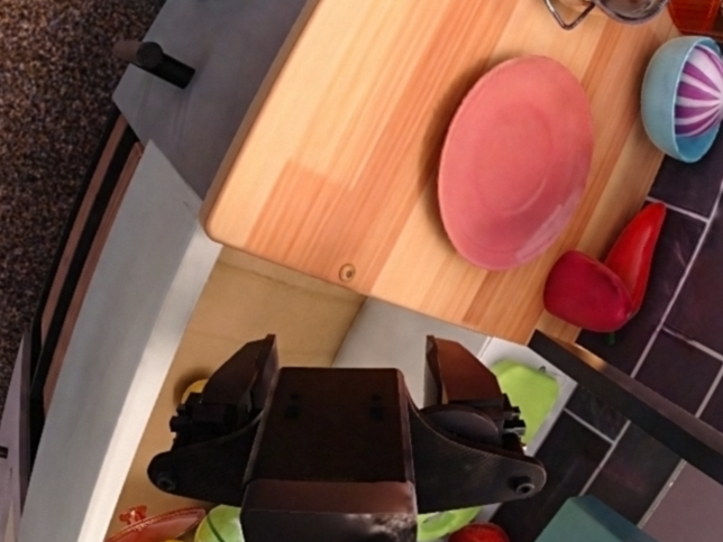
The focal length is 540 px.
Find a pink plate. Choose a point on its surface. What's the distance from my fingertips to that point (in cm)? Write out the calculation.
Where the fingertips would meet: pixel (352, 361), depth: about 18.5 cm
Pink plate: pixel (513, 134), depth: about 23.0 cm
Ahead = object depth - fingertip depth = 23.0 - 18.5 = 4.5 cm
Right of the fingertips: about 6.9 cm
Down from the fingertips: about -8.7 cm
Distance = sqrt(ahead^2 + right^2 + down^2) = sqrt(4.5^2 + 6.9^2 + (-8.7)^2) = 12.0 cm
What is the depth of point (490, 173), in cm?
22.9
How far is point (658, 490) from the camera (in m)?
0.270
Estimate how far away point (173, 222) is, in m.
0.209
